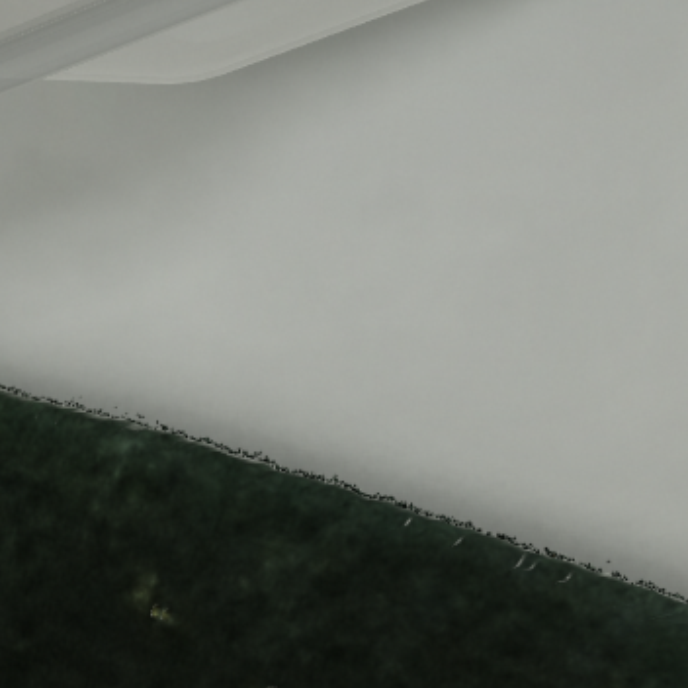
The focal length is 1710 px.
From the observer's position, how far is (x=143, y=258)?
19.7cm

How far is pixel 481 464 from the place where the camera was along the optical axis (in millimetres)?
174

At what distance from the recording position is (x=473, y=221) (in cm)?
17.6

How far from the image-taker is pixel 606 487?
6.58 inches

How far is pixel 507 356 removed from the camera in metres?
0.173

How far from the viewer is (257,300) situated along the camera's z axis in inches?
7.44

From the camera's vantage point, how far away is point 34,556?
0.191 m

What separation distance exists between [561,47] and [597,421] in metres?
0.038

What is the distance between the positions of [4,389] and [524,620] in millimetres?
80

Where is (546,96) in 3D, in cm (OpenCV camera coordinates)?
(2.0, -2.5, 17.2)

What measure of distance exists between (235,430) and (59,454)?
0.065 ft

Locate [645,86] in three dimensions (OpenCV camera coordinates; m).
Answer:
(0.029, -0.025, 0.167)

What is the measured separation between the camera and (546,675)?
151 mm

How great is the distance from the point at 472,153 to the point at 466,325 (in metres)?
0.018

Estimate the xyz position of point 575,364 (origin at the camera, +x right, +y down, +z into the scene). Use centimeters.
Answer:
(2.3, 0.2, 16.9)

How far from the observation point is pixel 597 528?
6.59 inches
